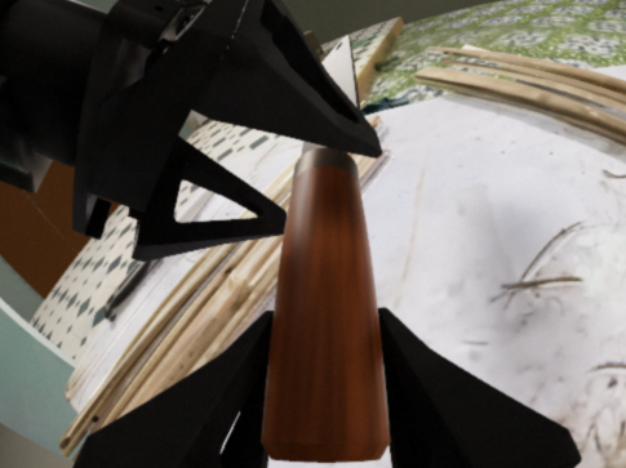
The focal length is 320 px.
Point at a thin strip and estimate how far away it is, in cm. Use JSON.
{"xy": [145, 361], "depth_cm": 24.6}
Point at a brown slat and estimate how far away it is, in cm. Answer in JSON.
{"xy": [502, 84], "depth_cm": 31.6}
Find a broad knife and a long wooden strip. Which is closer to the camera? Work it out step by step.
Broad knife: pixel (309, 424), depth ≈ 6.2 cm
Long wooden strip: pixel (211, 313), depth ≈ 25.7 cm
Comparison: 6.2 < 25.7
Closer: broad knife
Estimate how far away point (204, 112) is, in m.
0.067
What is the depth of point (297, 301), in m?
0.089
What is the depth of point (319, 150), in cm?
14.0
